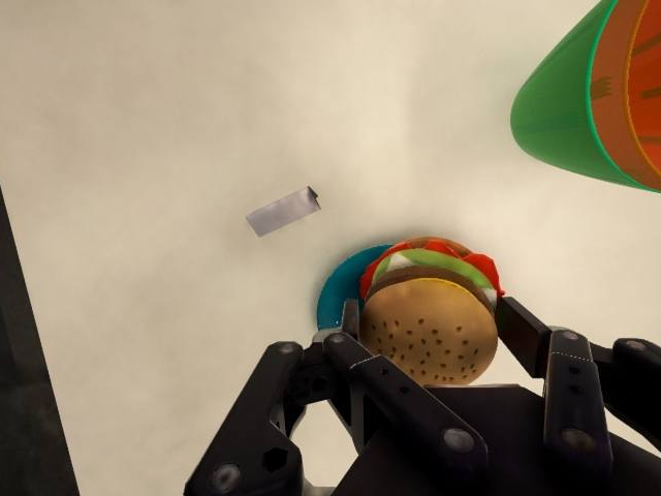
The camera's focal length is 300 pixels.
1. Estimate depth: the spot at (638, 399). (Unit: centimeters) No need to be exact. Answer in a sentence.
Looking through the camera, the spot at (638, 399) is about 9cm away.
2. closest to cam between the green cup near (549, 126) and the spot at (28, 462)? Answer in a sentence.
Of the green cup near (549, 126) and the spot at (28, 462), the one in front from the camera's view is the green cup near (549, 126).
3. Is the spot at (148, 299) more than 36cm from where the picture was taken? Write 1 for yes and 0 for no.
0
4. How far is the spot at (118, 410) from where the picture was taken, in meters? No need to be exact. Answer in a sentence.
The spot at (118, 410) appears at a camera distance of 0.25m.
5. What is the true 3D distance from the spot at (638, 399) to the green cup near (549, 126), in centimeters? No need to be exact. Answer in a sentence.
The spot at (638, 399) and the green cup near (549, 126) sit about 10cm from each other.
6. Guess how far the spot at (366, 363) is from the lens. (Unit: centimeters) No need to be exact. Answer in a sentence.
The distance from the camera to the spot at (366, 363) is 9cm.
